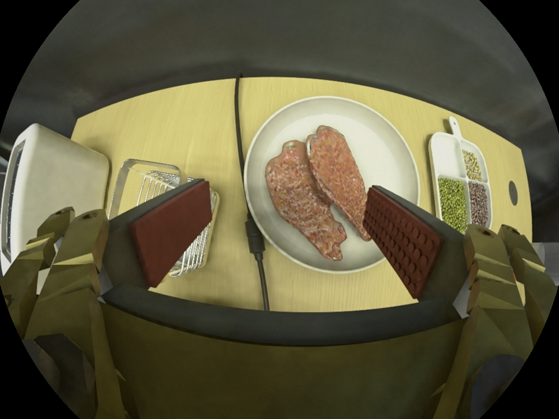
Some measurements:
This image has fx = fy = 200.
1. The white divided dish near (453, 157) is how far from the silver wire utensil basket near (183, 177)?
roughly 38.2 centimeters
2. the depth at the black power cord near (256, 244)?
roughly 20.0 centimeters
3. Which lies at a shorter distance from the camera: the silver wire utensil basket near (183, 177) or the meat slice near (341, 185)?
the silver wire utensil basket
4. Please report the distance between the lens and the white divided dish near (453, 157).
roughly 23.7 centimeters
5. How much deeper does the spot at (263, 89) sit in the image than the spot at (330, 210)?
roughly 3.6 centimeters
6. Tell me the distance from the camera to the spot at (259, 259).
roughly 20.0 centimeters
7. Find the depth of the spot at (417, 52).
roughly 20.3 centimeters
